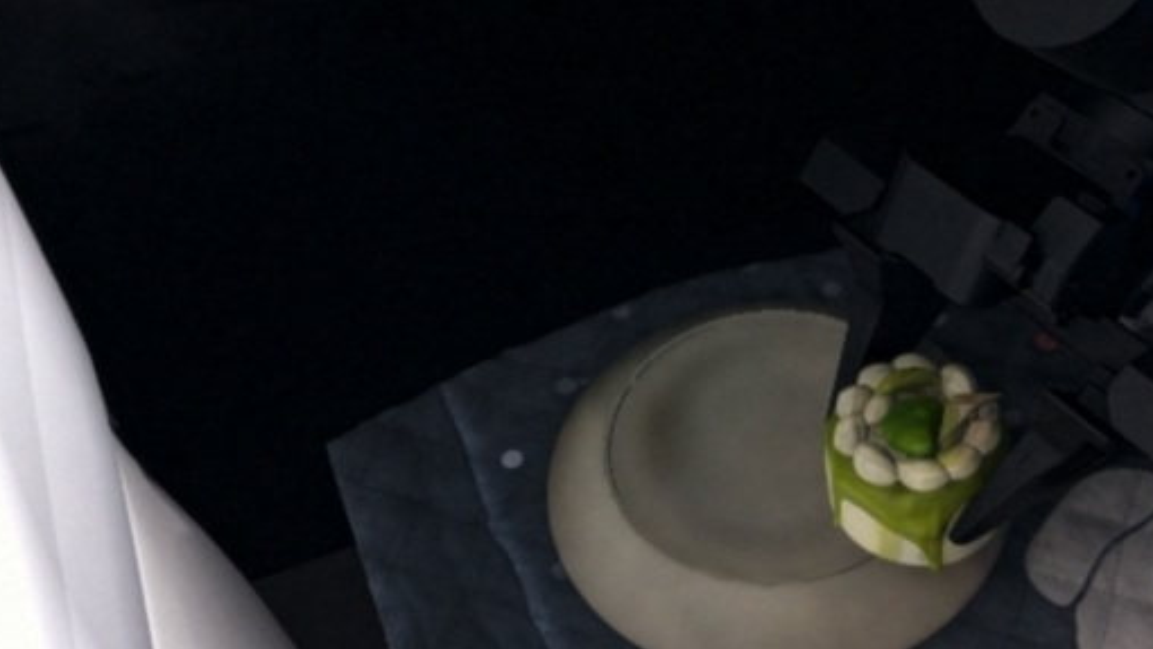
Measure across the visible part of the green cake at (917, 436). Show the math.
Actual span ≈ 7.4 cm
Opposite edges: (903, 563), (927, 359)
Span in pixels = √((927 − 903)² + (563 − 359)²) = 205 px
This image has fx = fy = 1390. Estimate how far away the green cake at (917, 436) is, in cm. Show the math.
Depth = focal length × actual span / span in pixels = 1390 × 7.4 / 205 = 50.2 cm
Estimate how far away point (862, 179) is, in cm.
50.1
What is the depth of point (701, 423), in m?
0.594
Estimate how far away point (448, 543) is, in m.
0.605
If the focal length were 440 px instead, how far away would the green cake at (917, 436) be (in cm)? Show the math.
Depth = focal length × actual span / span in pixels = 440 × 7.4 / 205 = 15.9 cm
